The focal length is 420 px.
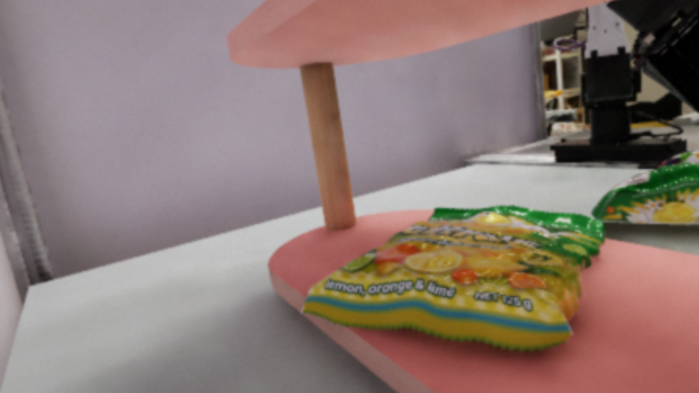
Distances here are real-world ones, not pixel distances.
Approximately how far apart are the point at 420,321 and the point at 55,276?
0.540 m

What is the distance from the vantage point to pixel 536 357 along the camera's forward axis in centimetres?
16.3

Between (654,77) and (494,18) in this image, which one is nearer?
(494,18)

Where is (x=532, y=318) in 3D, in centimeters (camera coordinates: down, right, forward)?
(5.0, 7.5, 16.7)

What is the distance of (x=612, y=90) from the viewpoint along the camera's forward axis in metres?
0.614

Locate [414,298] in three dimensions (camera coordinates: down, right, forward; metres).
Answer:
(0.048, 0.032, 0.200)

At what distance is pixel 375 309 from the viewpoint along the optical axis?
21.3 centimetres

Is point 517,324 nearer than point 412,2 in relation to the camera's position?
Yes

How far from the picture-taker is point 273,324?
304mm

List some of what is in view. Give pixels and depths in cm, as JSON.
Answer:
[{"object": "green yellow candy bag", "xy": [670, 204], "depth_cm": 32.5}]

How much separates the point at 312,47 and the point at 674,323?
0.256 meters

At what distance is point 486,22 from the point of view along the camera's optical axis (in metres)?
0.261

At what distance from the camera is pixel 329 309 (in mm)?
227

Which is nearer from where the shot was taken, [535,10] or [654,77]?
[535,10]

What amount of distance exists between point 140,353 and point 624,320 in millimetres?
288

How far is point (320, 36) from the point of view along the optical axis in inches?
9.90

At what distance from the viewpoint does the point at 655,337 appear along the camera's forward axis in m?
0.159

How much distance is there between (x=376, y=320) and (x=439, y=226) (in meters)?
0.093
